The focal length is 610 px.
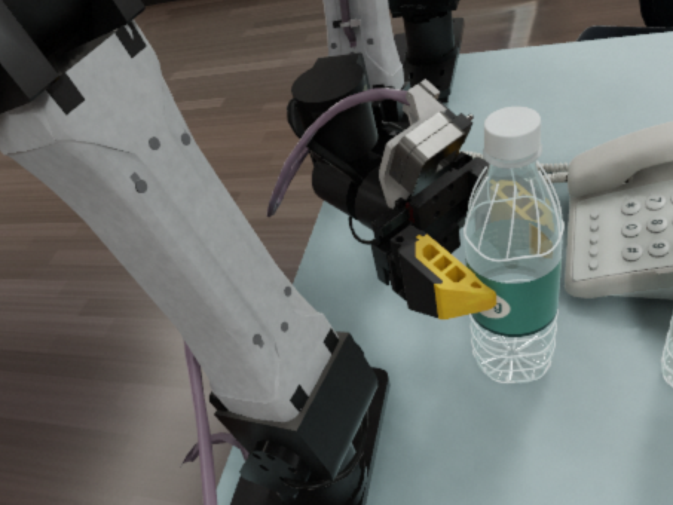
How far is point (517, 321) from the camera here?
423 millimetres

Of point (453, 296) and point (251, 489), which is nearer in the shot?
point (453, 296)

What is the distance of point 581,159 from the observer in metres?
0.600

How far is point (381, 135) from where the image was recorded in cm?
54.1

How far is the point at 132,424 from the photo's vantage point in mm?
1453

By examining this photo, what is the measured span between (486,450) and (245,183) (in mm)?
1728

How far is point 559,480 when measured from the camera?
1.414ft

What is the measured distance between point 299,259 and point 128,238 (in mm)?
1495

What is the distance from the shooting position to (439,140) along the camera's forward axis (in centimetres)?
39.6

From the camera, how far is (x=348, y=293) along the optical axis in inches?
23.65

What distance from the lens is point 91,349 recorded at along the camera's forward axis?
166.8 centimetres

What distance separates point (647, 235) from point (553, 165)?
0.171 meters

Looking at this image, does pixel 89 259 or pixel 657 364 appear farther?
pixel 89 259

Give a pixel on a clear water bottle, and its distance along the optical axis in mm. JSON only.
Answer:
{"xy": [520, 230], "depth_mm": 374}

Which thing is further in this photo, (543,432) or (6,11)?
(543,432)

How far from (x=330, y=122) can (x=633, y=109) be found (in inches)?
16.60

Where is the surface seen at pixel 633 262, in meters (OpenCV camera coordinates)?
(0.238, 0.008, 0.510)

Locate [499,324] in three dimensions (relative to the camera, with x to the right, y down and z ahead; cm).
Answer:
(11.2, 5.0, 43.0)
